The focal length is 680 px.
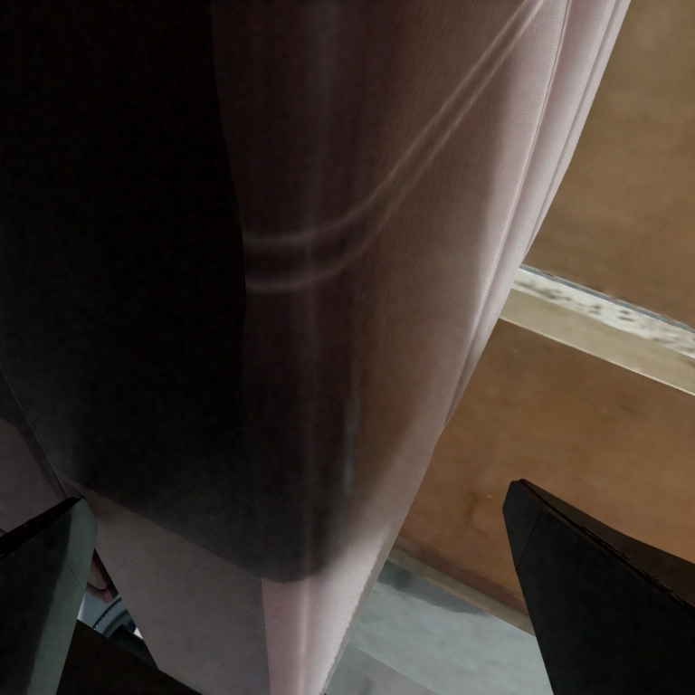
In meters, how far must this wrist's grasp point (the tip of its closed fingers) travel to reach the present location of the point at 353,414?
0.049

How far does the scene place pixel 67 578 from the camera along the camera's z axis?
12.7cm

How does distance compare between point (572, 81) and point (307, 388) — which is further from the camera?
point (572, 81)

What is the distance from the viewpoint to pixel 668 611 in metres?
0.082

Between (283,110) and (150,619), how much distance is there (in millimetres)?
177

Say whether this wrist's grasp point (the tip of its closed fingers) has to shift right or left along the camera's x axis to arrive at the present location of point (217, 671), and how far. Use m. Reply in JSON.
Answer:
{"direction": "left", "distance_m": 0.029}

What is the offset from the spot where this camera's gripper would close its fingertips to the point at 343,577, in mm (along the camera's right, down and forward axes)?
(9, 25, 17)

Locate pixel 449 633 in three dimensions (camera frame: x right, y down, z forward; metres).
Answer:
(0.162, 0.455, 1.077)

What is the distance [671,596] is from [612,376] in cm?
55.7

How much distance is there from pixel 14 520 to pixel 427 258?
17.8 centimetres

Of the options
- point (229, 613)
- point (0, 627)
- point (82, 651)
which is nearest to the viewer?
point (0, 627)

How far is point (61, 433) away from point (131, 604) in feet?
0.300

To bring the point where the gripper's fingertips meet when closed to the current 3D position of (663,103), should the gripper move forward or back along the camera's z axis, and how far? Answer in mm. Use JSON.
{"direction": "forward", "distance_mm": 303}

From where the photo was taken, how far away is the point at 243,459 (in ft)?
0.306

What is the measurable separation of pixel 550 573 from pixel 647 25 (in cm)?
40.9

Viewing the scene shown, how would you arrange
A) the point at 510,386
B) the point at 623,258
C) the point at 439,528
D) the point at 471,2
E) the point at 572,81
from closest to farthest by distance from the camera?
the point at 471,2 → the point at 572,81 → the point at 623,258 → the point at 510,386 → the point at 439,528

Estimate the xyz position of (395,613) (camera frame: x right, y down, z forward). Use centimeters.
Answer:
(8.0, 43.9, 112.0)

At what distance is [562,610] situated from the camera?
115 mm

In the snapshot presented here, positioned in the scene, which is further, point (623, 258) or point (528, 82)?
point (623, 258)

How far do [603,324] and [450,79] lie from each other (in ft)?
1.748

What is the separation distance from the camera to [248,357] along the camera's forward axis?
0.075 meters

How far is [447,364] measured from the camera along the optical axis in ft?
0.606

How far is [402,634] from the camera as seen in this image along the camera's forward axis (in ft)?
3.813

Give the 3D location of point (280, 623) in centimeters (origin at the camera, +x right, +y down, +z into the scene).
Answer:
(-1.4, 5.8, 14.2)

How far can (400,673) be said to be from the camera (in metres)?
1.277

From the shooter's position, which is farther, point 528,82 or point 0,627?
point 528,82

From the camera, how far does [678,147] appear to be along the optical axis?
454 mm
